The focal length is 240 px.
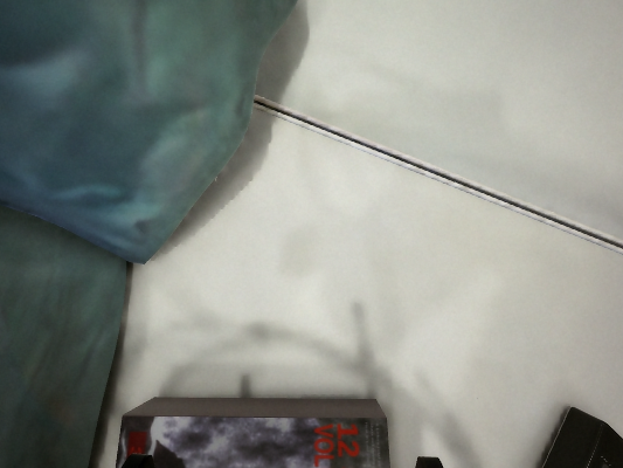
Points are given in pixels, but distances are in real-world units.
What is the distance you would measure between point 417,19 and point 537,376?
0.355 metres

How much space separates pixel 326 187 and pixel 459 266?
0.138 metres

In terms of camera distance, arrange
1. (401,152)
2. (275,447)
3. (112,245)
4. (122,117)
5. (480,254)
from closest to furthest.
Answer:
(122,117) < (275,447) < (112,245) < (480,254) < (401,152)

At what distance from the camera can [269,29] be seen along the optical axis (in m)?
0.190

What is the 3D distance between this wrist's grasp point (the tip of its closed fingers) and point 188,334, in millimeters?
140

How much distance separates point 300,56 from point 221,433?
0.337 m

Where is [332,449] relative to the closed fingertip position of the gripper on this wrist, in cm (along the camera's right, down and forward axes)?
(2.2, 5.7, 5.6)

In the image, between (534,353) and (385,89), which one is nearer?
(534,353)

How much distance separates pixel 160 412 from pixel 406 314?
0.190 m

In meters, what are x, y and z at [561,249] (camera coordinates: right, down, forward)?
(0.236, 0.015, 0.224)

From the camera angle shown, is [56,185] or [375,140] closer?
[56,185]

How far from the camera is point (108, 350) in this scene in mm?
184

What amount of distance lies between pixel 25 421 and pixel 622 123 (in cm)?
51.9

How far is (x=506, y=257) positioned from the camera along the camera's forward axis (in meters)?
0.215

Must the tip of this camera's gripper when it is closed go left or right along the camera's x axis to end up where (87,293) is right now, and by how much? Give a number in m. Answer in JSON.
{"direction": "left", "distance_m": 0.152}

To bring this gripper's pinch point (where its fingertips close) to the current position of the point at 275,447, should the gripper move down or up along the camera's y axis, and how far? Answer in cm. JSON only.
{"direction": "down", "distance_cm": 5.7}

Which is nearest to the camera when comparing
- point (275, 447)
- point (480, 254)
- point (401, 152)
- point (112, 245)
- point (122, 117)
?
point (122, 117)

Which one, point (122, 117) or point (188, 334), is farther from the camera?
point (188, 334)

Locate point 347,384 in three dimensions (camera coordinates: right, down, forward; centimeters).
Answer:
(2.8, 11.6, 18.6)

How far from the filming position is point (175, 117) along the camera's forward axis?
0.463 feet

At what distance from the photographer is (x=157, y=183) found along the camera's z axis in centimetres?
15.6

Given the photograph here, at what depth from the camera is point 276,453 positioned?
5.91 inches

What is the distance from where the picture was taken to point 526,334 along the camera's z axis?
0.640ft

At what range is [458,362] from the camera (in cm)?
18.8

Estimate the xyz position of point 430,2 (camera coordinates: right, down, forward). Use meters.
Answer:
(0.130, -0.251, 0.260)

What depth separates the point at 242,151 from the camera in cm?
23.7

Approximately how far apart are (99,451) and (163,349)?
8.1cm
